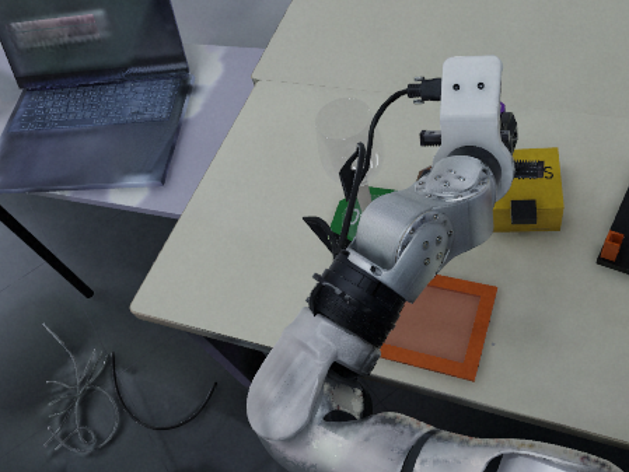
Does the dark laptop seen at (x=125, y=116) appear deeper in the image than the spot at pixel (x=196, y=257)?
yes

How long would a straight line from the dark laptop seen at (x=125, y=116) to the spot at pixel (x=343, y=363) be? Round it.
92 cm

How far is the spot at pixel (x=534, y=191) from me, looking through this camera? Round it.
70 cm

